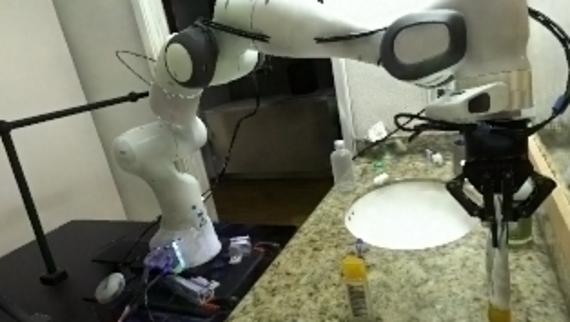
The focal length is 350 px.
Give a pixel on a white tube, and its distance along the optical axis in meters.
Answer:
[500,266], 0.474 meters

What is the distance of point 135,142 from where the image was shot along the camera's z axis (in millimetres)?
828

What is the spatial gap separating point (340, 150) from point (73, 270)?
0.992 metres

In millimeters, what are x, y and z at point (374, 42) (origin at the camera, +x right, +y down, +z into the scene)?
(153, -201, 597)

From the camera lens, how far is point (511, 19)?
1.332 feet

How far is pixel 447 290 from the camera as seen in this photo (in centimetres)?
62.4

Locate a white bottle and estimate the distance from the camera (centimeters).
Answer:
(356,308), 58.8 centimeters

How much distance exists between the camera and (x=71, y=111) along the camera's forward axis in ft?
4.075

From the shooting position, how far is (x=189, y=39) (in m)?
0.616

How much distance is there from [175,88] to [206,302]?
1.709 feet

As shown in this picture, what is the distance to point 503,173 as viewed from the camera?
451mm

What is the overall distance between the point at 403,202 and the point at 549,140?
1.707 feet

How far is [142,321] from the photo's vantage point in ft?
2.943

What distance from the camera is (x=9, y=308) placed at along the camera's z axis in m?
0.911

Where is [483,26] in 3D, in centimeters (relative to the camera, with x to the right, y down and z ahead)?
(23.7, -16.0, 41.5)

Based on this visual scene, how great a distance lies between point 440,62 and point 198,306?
77.9cm

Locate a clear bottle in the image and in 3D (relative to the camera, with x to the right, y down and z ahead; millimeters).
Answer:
(347,170), at (197, 28, 1107)
